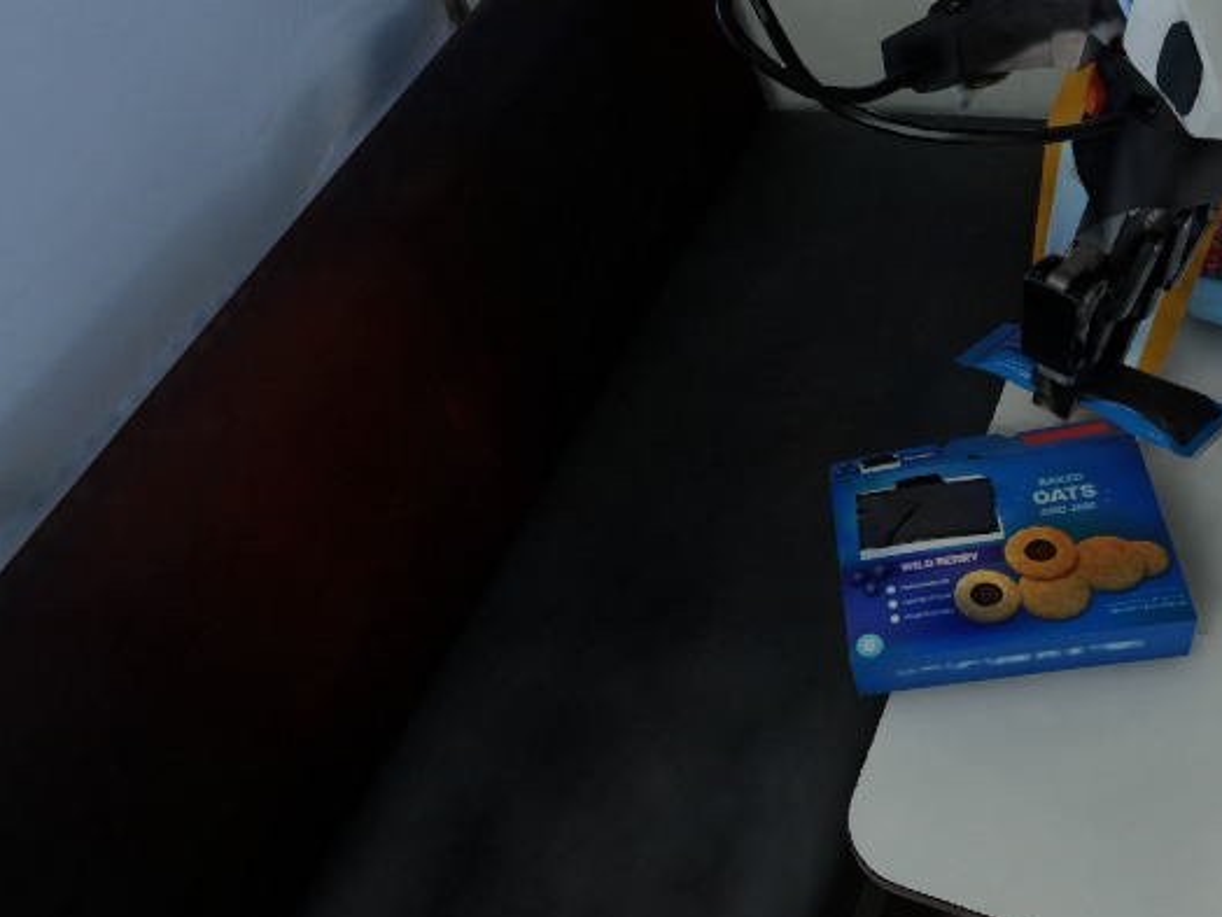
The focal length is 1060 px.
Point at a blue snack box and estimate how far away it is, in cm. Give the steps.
Location: (1031, 528)
Opposite edges: (842, 574), (1168, 534)
Apparent size = sqrt((1168 - 842)^2 + (574 - 534)^2) = 328 px
Actual size: about 19.5 cm
Depth = focal length * actual size / apparent size = 1060 * 19.5 / 328 = 63.0 cm
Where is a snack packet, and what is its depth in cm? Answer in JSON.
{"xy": [1206, 418], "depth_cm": 52.0}
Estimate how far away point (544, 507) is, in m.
1.18
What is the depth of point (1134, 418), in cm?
51.7
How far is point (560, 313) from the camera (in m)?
1.20
